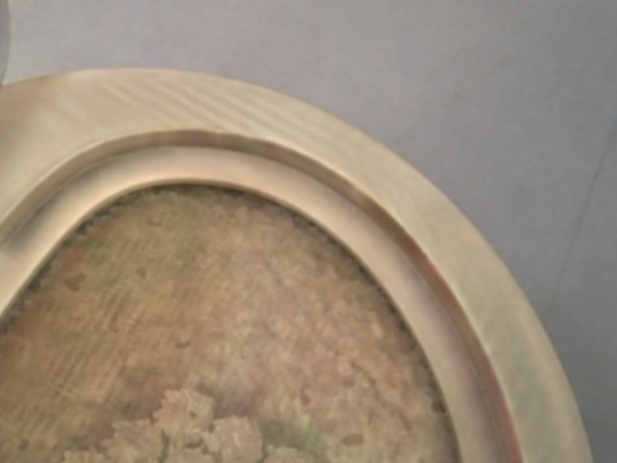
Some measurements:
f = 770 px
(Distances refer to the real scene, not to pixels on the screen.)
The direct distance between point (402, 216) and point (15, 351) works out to 91 mm.
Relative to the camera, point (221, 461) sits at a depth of 164 mm.
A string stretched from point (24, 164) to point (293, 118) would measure 64 mm.
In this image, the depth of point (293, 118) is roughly 182 mm.
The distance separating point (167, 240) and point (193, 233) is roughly 6 mm.
